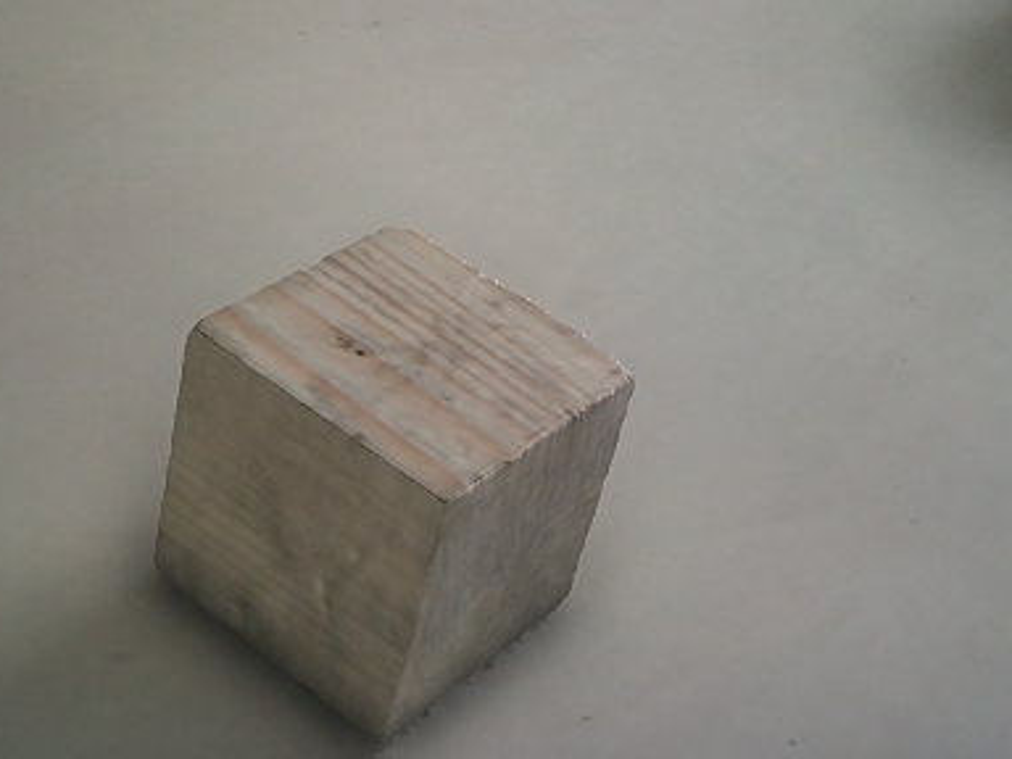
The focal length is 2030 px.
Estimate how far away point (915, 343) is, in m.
0.425
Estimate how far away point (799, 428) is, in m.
0.392
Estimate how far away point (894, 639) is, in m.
0.350
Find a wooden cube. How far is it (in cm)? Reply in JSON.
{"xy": [444, 451], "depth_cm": 28.4}
